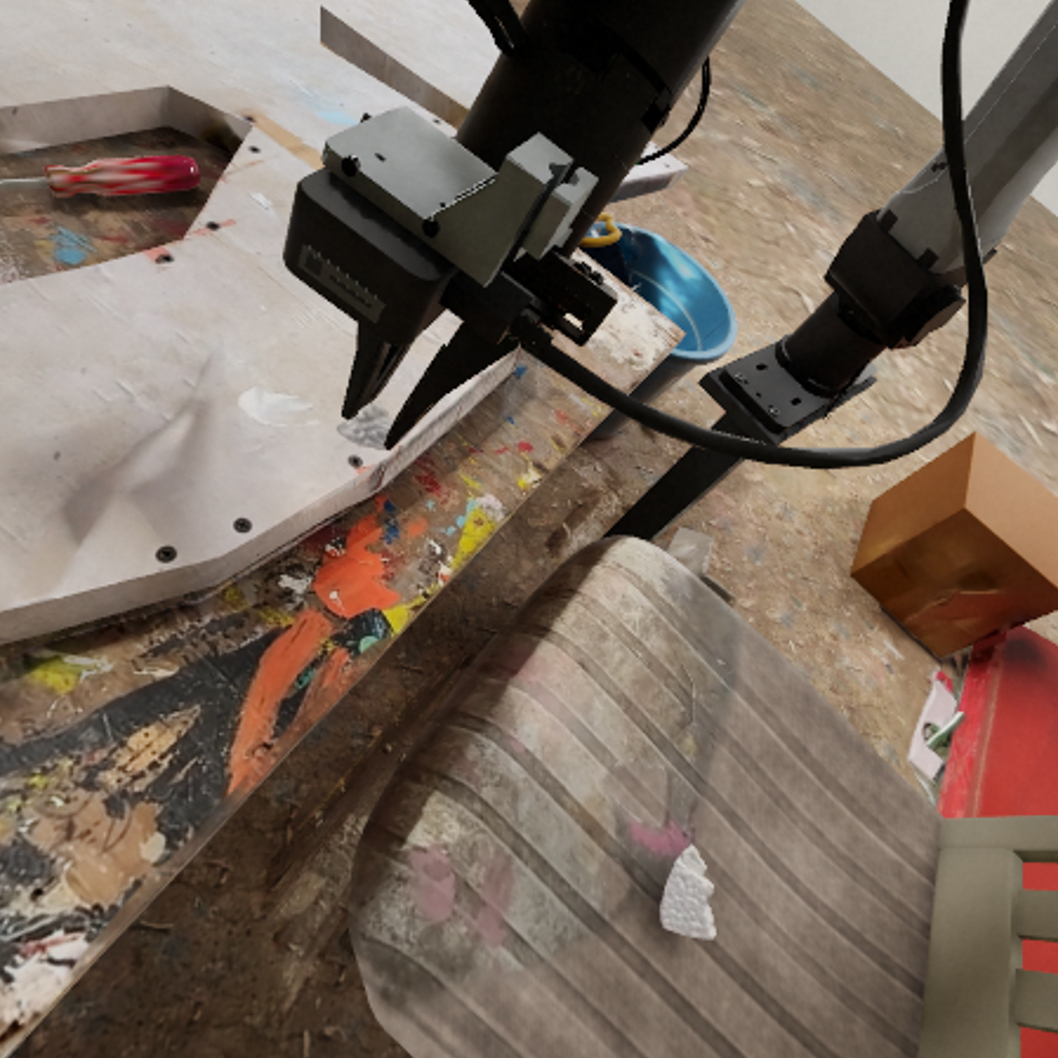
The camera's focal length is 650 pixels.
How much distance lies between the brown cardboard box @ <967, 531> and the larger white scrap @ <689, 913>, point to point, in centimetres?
about 100.3 centimeters

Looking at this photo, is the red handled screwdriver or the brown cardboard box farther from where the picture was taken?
the brown cardboard box

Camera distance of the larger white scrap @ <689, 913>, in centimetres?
about 41.9 centimeters

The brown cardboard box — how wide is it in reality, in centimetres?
about 35.9 centimeters

